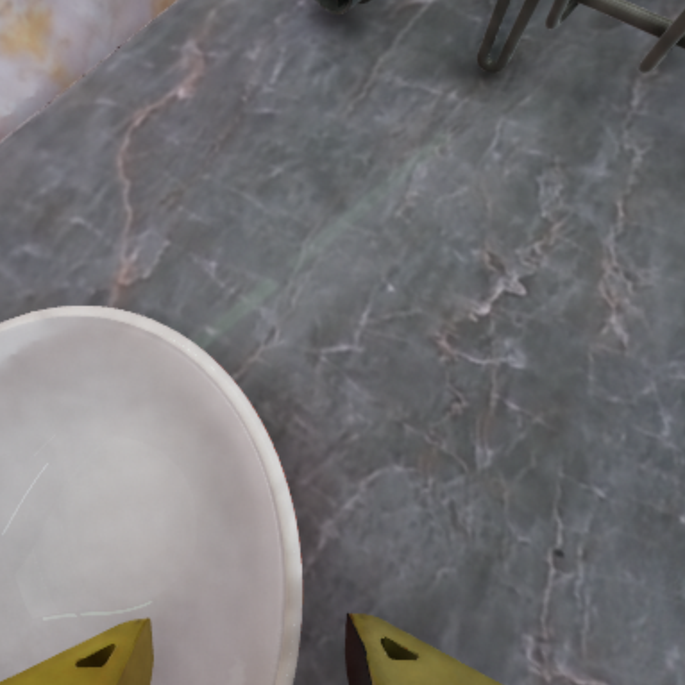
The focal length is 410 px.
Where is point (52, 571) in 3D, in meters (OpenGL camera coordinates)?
(-0.094, -0.071, -0.121)

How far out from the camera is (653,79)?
169 mm

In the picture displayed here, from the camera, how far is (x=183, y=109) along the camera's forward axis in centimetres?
16.6

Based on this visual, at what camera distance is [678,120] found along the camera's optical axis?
16.6cm

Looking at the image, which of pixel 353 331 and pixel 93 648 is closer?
pixel 93 648

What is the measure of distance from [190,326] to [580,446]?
0.134m

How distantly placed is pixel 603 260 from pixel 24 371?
0.190 m

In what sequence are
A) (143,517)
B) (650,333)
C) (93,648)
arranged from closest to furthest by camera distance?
(93,648)
(143,517)
(650,333)

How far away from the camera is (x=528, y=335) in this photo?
15.2 cm

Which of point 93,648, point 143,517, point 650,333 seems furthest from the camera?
point 650,333

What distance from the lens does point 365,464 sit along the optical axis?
0.143 meters

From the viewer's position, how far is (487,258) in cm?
15.6

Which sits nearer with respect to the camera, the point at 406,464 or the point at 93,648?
the point at 93,648

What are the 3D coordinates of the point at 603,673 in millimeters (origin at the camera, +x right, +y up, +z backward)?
(63, -84, -137)

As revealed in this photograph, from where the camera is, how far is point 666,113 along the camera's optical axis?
0.166 metres

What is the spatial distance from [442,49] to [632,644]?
20.9cm

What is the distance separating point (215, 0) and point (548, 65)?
0.516 feet

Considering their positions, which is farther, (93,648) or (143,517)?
(143,517)

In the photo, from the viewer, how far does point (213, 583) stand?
121 mm

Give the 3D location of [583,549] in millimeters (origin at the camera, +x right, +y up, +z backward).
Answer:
(63, -56, -142)

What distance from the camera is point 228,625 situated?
112 millimetres

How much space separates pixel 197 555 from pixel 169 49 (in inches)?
8.70

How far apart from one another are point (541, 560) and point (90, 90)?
0.863 feet
